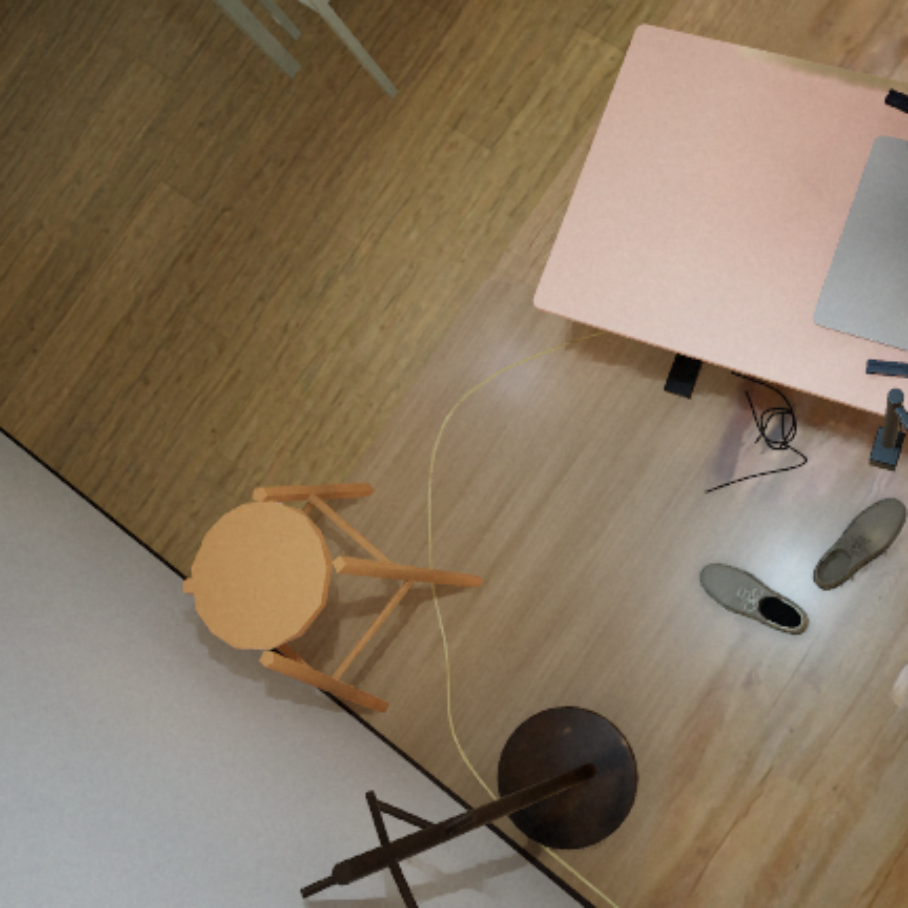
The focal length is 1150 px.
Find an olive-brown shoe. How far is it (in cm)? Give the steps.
Location: (881, 530)
Edges: (817, 586), (901, 502)
Span in pixels = √((901 − 817)² + (586 − 502)²) = 119 px
Real span ≈ 31.0 cm
Distance from the camera = focal length × real span ÷ span in pixels = 1150 × 31.0 ÷ 119 = 299.6 cm
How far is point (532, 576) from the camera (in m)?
3.15
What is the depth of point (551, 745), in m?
3.01
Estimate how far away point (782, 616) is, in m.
2.96
